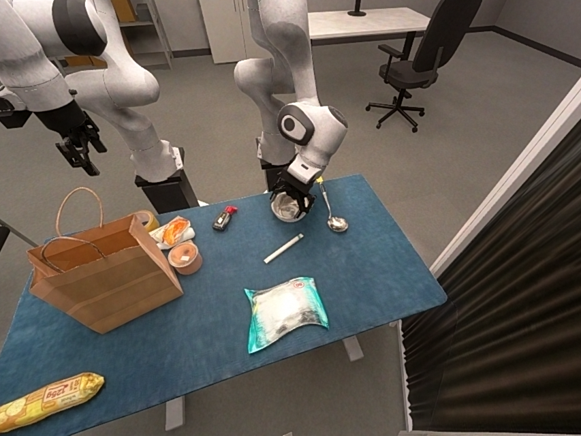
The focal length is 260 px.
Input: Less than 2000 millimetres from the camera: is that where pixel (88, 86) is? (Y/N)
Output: Y
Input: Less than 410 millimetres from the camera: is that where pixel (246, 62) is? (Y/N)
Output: N
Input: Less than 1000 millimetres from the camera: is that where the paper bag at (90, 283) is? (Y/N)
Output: Y
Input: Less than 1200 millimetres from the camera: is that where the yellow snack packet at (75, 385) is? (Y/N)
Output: Y
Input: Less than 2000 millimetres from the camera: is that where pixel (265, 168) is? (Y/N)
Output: Y
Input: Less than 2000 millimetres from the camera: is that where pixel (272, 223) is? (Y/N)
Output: Y
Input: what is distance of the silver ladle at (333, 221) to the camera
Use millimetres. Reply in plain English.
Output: Measured from the camera, the silver ladle at (333, 221) is 926 millimetres away.
